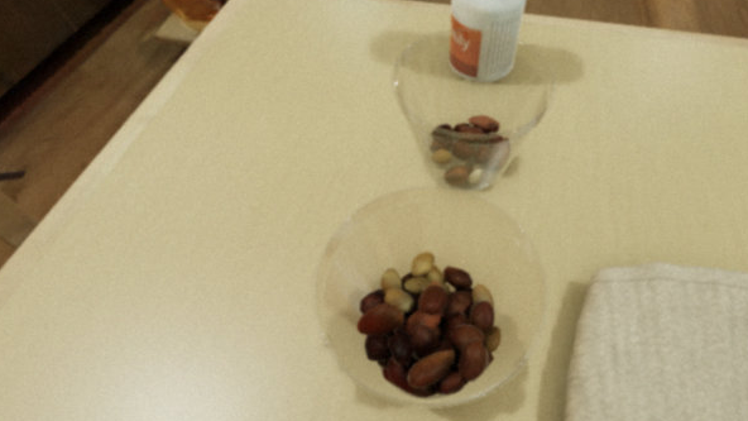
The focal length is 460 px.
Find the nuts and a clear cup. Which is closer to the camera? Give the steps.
Nuts: at (431, 296), depth: about 19.9 cm
Clear cup: at (518, 91), depth: about 27.9 cm
Comparison: 19.9 < 27.9
Answer: nuts
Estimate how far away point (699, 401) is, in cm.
18.4
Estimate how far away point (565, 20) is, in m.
0.397
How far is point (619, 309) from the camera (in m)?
0.211
